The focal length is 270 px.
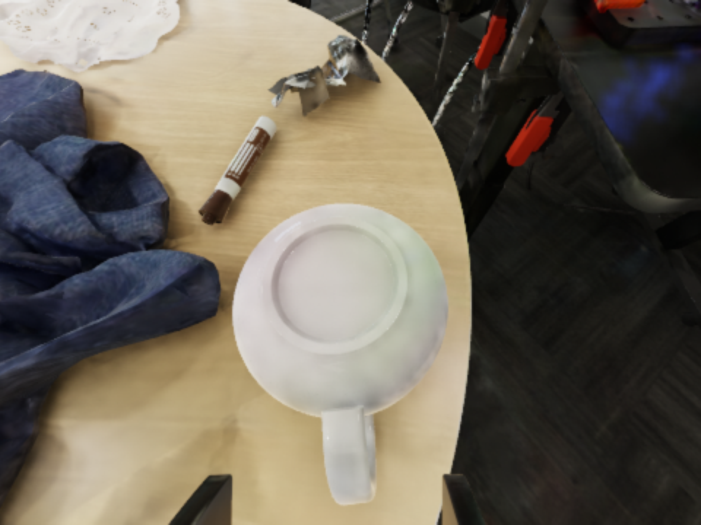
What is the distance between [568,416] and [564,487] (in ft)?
0.597

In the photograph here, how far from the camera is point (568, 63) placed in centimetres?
19.6

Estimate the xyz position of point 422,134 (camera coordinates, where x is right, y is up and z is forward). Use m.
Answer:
(0.079, 0.133, 0.274)

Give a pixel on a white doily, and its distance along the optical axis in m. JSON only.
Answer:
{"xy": [151, 25], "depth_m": 0.382}

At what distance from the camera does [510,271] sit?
36.79 inches

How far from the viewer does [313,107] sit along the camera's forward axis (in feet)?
0.899

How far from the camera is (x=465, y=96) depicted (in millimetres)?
1321

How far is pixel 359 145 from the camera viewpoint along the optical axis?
0.275 meters

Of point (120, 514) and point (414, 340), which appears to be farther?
point (120, 514)

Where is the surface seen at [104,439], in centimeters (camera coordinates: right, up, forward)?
(-15.1, -11.2, 18.9)

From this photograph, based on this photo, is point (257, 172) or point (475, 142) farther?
point (475, 142)

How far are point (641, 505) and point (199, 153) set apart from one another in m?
1.258

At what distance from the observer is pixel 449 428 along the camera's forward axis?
16.8cm

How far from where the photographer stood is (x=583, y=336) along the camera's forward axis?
0.821 m

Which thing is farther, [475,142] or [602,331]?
[602,331]

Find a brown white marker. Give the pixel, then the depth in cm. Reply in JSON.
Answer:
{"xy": [260, 129], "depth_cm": 26.9}

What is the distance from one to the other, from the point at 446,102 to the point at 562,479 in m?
1.363

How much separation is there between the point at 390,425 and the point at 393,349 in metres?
0.093

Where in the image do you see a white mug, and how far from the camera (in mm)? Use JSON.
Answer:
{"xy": [371, 302], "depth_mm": 118}

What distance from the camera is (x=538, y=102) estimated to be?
35.0 cm
